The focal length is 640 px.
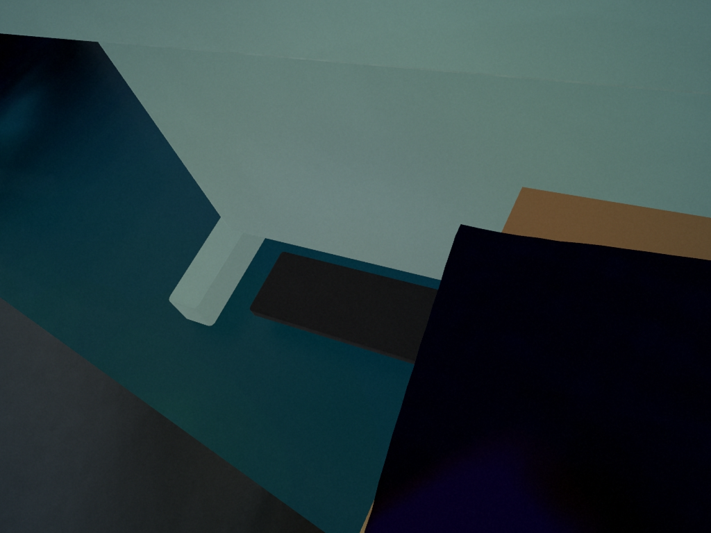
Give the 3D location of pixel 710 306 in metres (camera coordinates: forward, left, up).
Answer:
(0.236, -0.132, -0.015)

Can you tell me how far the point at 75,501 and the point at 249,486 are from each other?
3.59 inches

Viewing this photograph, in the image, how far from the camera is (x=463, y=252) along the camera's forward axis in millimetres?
287

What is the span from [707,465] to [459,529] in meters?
0.085

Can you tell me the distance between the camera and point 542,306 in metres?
0.259

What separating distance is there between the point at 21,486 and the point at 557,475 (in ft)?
0.552

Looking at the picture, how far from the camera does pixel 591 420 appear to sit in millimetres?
228

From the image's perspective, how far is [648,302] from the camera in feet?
0.802

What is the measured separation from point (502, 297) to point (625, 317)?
0.159 ft

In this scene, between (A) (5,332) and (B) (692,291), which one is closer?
(A) (5,332)

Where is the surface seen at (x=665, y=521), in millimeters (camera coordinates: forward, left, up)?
(204, -100, -82)

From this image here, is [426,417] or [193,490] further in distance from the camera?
[426,417]

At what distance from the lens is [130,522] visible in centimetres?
19.7

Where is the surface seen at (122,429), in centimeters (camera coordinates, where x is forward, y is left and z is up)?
(18.5, 6.8, -4.7)

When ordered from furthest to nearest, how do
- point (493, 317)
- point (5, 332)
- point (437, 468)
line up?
point (493, 317), point (437, 468), point (5, 332)

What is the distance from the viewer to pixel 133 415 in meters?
0.188

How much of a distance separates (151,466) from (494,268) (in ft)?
0.521

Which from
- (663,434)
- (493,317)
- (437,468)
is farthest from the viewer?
(493,317)

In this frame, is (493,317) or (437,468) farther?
(493,317)

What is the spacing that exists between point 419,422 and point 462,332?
0.042 metres

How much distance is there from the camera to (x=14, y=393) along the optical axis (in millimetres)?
151

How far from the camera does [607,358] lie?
0.238 meters

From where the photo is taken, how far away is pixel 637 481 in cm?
21.3
